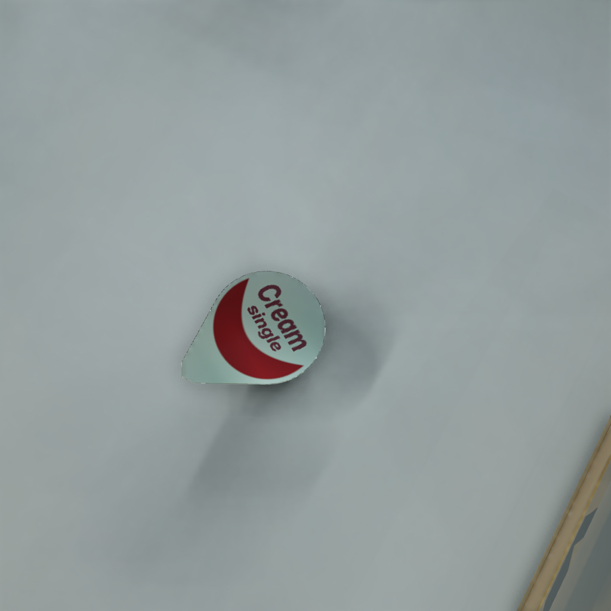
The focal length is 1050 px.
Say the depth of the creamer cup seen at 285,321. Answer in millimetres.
312
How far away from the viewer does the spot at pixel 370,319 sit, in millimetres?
343
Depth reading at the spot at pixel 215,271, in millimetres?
344
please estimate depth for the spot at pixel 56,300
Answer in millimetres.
339
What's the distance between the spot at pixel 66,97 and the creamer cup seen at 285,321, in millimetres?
116
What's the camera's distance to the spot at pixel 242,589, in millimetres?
317
